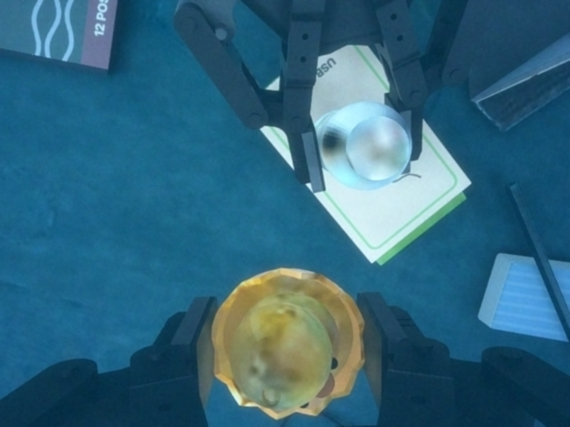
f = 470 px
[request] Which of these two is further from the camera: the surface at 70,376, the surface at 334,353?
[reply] surface at 334,353
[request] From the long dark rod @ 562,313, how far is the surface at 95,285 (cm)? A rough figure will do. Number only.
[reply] 34
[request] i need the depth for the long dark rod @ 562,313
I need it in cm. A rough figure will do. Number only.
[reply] 33
